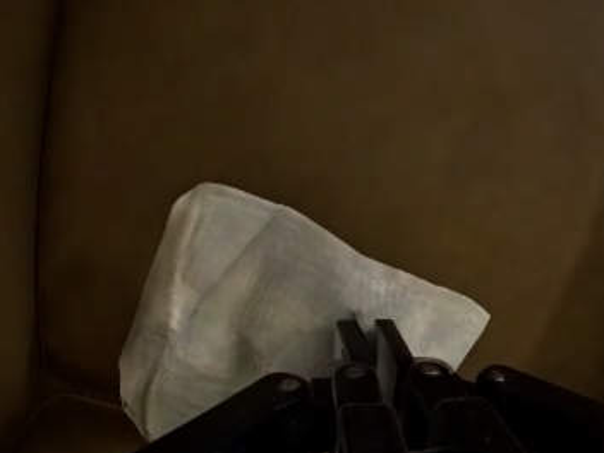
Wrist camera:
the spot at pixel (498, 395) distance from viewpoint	4.4 in
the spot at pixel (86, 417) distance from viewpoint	12.7 in
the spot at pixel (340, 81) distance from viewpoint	9.6 in
